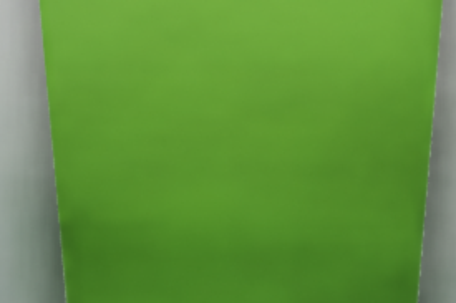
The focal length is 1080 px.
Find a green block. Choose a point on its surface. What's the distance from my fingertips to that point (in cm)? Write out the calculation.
Where the fingertips would meet: at (271, 272), depth ≈ 8.9 cm
Green block: at (304, 163), depth ≈ 8.8 cm
Forward = object depth - fingertip depth = 8.8 - 8.9 = -0.1 cm
Right of the fingertips ≈ 0.3 cm
Down from the fingertips ≈ -0.9 cm
Straight-line distance = sqrt(forward^2 + right^2 + down^2) = sqrt((-0.1)^2 + 0.3^2 + (-0.9)^2) = 1.0 cm
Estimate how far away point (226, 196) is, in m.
0.09
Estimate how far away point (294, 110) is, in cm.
8.5
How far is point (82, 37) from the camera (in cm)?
8.3
